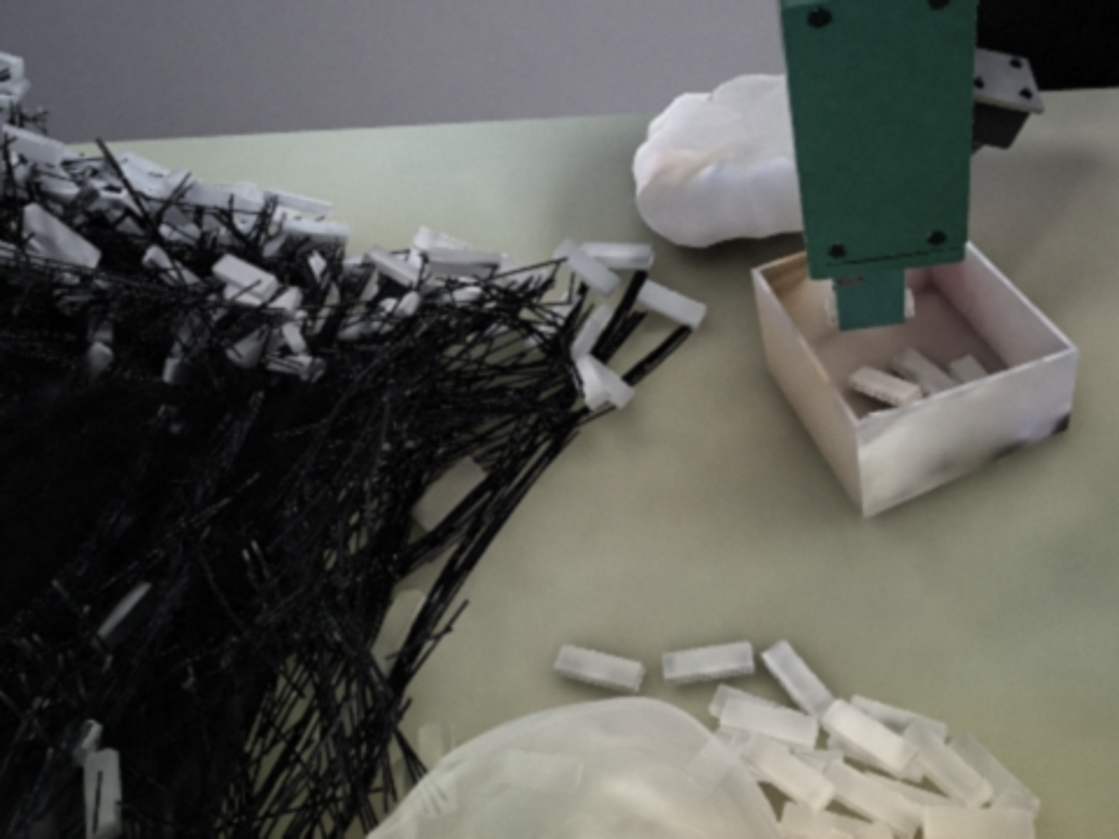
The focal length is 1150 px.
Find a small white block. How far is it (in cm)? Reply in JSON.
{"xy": [611, 677], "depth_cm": 41.7}
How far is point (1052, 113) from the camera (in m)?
0.565
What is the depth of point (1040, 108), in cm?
35.5
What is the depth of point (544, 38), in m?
2.062
